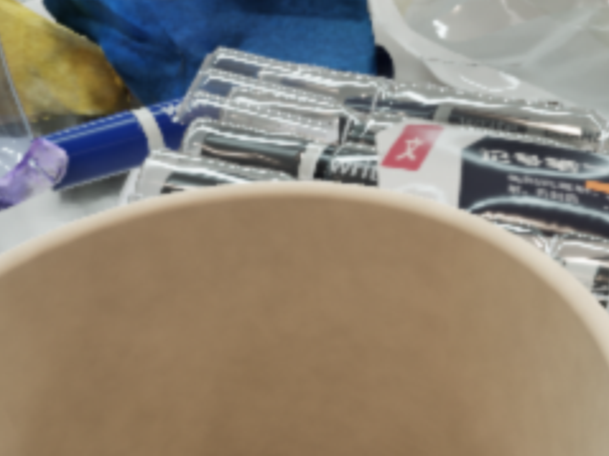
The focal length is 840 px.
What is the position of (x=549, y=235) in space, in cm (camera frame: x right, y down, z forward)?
(6.1, 0.2, 20.4)

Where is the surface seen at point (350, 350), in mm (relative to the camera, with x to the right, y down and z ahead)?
(6, 16, 107)

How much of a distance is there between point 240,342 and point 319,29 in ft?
0.752

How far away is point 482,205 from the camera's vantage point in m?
0.213

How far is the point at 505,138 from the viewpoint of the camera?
9.48 inches

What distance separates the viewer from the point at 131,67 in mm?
334

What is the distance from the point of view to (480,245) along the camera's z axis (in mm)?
88

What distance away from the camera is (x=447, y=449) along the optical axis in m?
0.107

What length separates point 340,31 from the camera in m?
0.319

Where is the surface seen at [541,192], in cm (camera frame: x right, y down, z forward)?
(6.1, -0.9, 21.1)

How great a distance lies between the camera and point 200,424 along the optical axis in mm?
113

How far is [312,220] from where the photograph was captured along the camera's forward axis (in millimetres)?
98

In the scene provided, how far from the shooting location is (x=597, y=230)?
201 millimetres
